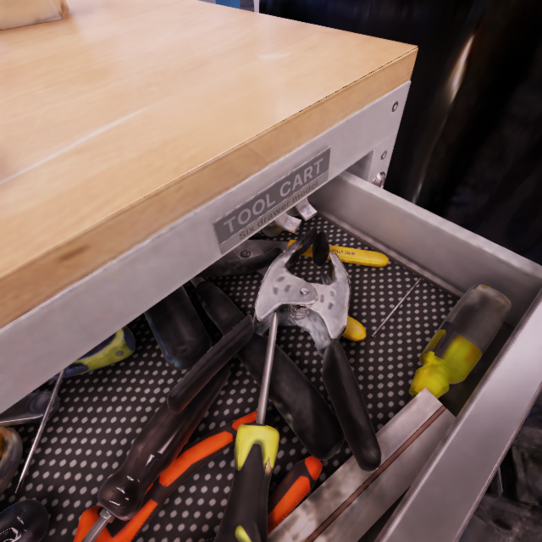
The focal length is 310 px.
Q: If you stretched a string from the surface at (x=230, y=60) straight to the surface at (x=73, y=286), how long would it be? Answer in mm. Tell me briefly.
A: Looks like 182 millimeters.
Q: Estimate the distance that separates the surface at (x=113, y=524) and the black screwdriver located at (x=124, y=504). Answer in mm. Tell me briefly.
A: Roughly 22 millimeters.
Q: From the camera, how far is the surface at (x=73, y=286)? Answer in mm. Tell me briefly.
A: Close to 124 millimeters.
Q: What is the distance between the surface at (x=395, y=400) and the surface at (x=141, y=185), measured point to point? Answer in mm. Tell me briefly.
A: Just about 179 millimeters.
